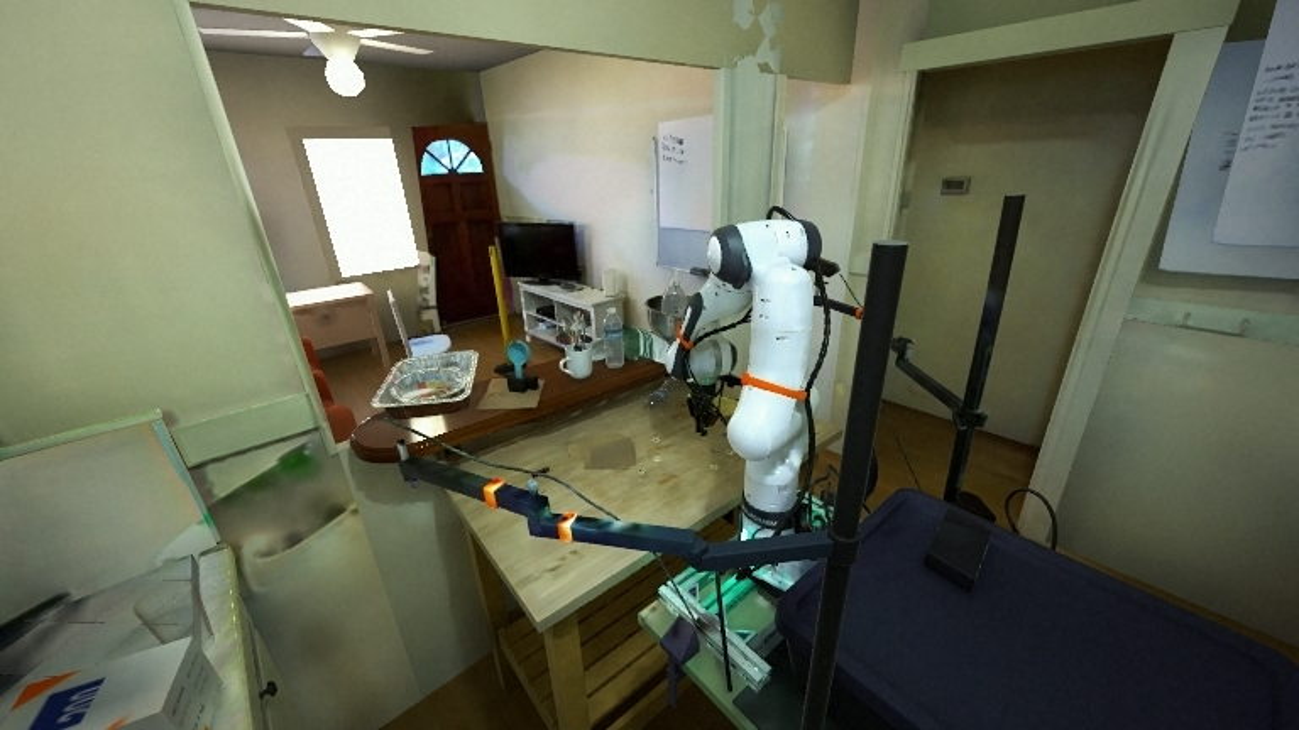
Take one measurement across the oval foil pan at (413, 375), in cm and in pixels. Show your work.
True span ≈ 21.6 cm
Edge pixels: (392, 388), (468, 380)
Span in pixels = √((468 − 392)² + (388 − 380)²) = 76 px
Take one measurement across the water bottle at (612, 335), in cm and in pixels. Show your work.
True span ≈ 18.2 cm
Edge pixels: (611, 314), (615, 368)
Span in pixels = √((615 − 611)² + (368 − 314)²) = 54 px
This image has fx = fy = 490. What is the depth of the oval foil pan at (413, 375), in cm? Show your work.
Depth = focal length × true span ÷ span in pixels = 490 × 21.6 ÷ 76 = 139.3 cm
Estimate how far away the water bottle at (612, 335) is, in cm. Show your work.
Depth = focal length × true span ÷ span in pixels = 490 × 18.2 ÷ 54 = 165.1 cm
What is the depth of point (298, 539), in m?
1.31
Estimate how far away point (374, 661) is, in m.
1.56
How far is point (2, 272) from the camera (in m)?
0.87
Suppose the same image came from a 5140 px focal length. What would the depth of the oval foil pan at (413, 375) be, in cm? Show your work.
Depth = focal length × true span ÷ span in pixels = 5140 × 21.6 ÷ 76 = 1460.8 cm
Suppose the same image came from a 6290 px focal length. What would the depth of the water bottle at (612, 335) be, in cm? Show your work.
Depth = focal length × true span ÷ span in pixels = 6290 × 18.2 ÷ 54 = 2120.0 cm
